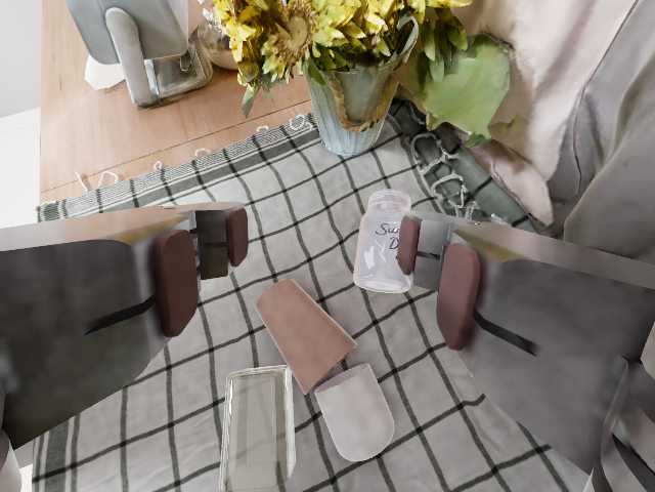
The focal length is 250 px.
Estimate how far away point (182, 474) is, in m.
0.272
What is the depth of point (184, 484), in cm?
26.9
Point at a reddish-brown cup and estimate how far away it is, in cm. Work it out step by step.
Pixel: (315, 336)
Edge pixels: (258, 297), (331, 369)
Size in the image = √((331 - 258)² + (369 - 297)²) = 103 px
Actual size ≈ 11.2 cm
Depth = focal length × actual size / size in the image = 250 × 11.2 / 103 = 27.2 cm
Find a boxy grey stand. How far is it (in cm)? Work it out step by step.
Pixel: (153, 28)
Edge pixels: (95, 60), (187, 17)
Size in the image = √((187 - 95)² + (60 - 17)²) = 102 px
Actual size ≈ 17.0 cm
Depth = focal length × actual size / size in the image = 250 × 17.0 / 102 = 41.7 cm
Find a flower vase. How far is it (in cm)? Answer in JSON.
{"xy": [303, 34], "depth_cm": 20.1}
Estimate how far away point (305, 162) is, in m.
0.415
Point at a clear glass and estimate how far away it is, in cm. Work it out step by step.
Pixel: (247, 441)
Edge pixels: (223, 428), (293, 428)
Size in the image = 293 - 223 = 70 px
Actual size ≈ 7.0 cm
Depth = focal length × actual size / size in the image = 250 × 7.0 / 70 = 25.0 cm
